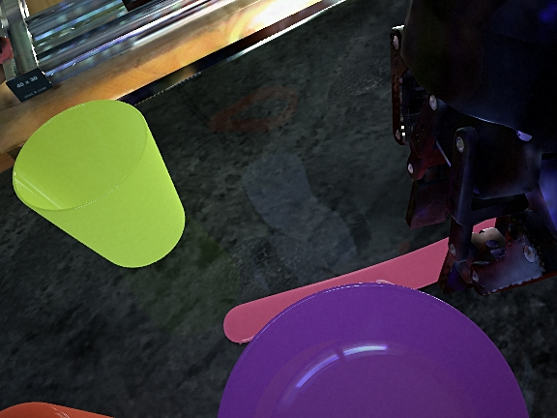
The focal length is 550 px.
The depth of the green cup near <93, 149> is 346mm.
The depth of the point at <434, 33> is 164mm.
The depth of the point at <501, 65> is 155mm.
